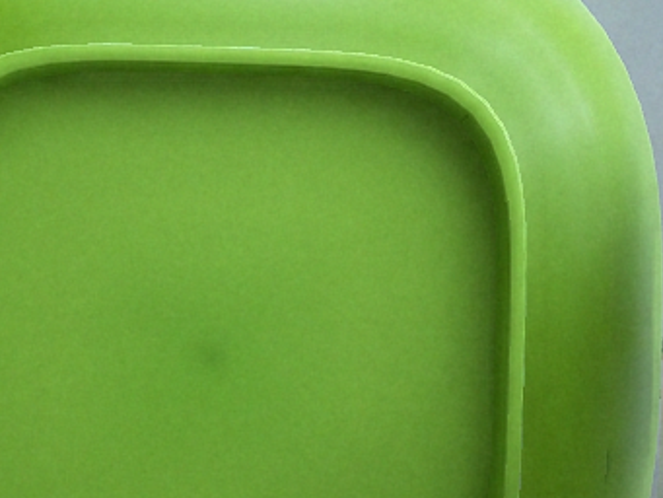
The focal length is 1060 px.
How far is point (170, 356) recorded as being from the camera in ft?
0.277

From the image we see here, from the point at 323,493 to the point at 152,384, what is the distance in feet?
0.053

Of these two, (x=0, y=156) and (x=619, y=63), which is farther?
(x=619, y=63)

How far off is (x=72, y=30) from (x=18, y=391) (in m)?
0.029

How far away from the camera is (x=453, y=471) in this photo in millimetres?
86

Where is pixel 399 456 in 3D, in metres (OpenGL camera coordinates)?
(0.005, -0.017, -0.086)

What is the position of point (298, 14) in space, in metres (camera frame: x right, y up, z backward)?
(-0.003, 0.019, -0.086)

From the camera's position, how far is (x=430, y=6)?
8.8 centimetres

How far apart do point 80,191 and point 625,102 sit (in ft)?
0.166

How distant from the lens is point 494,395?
0.280ft

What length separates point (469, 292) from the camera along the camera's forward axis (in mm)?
86

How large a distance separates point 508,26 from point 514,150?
1.1 centimetres

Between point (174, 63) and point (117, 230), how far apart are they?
14 mm

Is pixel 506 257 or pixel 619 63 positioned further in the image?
pixel 619 63

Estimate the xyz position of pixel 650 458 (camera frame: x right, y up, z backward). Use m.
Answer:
(0.031, -0.020, -0.105)

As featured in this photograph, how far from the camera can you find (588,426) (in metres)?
0.090

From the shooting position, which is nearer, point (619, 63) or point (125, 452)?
point (125, 452)

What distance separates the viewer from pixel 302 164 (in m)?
0.085

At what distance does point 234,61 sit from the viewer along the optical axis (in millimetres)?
81

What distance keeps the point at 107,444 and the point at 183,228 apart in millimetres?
18

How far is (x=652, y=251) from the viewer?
10.2 centimetres
